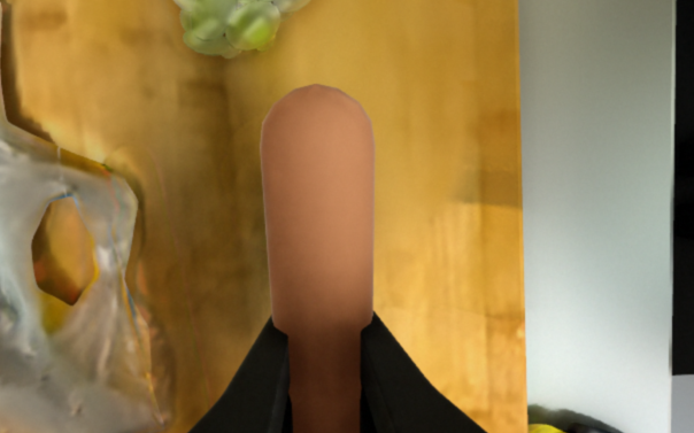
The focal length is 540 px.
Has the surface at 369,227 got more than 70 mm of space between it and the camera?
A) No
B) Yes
B
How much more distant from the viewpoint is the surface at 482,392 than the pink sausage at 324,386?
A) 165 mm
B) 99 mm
A
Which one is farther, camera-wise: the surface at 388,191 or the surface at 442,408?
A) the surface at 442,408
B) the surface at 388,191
B
